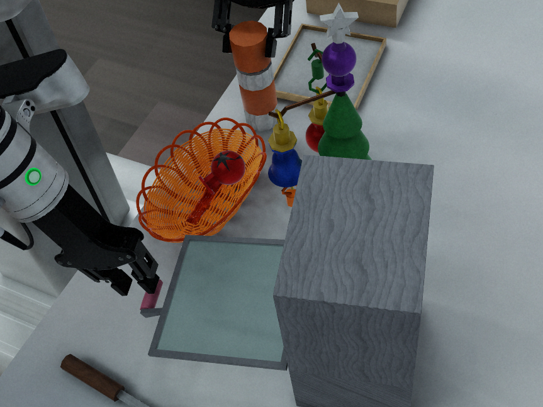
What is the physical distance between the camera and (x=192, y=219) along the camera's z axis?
0.83m

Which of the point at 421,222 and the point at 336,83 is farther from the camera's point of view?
the point at 336,83

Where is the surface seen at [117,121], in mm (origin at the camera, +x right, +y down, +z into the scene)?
(-421, -224, 1991)

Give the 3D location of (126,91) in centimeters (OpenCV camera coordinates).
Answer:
(-40.9, -31.6, 205.8)

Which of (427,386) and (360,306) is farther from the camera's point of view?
(427,386)

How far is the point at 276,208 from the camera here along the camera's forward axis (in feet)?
2.74

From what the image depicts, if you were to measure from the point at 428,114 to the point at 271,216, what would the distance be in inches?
9.34

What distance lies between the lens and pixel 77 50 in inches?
86.12

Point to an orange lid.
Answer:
(245,39)

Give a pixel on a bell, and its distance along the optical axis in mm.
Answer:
(280, 167), 744 mm

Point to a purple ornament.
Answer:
(337, 82)

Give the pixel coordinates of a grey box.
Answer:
(339,327)

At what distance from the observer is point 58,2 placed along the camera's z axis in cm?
234.1

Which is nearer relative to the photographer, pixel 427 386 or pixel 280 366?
pixel 280 366

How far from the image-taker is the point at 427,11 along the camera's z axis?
100.8cm

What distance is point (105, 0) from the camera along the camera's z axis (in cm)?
231.8

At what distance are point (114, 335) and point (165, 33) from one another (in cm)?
157.9

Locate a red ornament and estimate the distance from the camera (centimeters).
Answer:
(233, 172), 82.8 centimeters

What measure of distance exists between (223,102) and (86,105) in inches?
47.03

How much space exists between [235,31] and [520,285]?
406 millimetres

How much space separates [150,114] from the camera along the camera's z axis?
6.537 ft

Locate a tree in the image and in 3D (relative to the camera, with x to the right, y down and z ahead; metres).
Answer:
[341,137], at (0.069, -0.066, 0.730)

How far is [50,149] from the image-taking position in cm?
109.1
